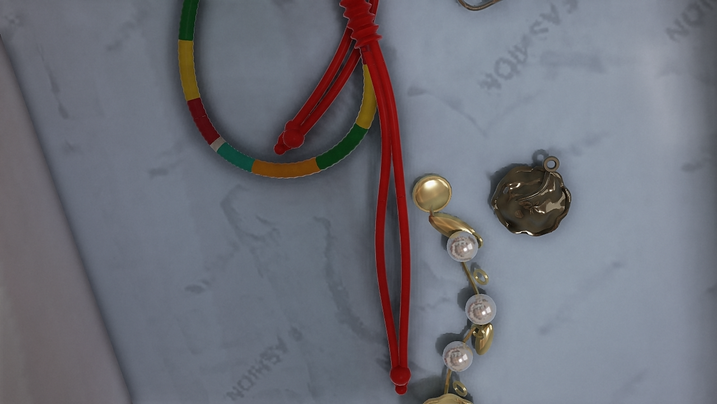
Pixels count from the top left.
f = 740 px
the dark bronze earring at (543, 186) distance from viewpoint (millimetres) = 145
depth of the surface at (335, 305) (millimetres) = 163
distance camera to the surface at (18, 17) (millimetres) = 154
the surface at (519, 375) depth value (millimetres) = 162
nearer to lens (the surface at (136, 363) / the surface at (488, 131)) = surface at (488, 131)
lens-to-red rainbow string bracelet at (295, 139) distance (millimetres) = 149
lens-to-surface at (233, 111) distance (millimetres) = 154
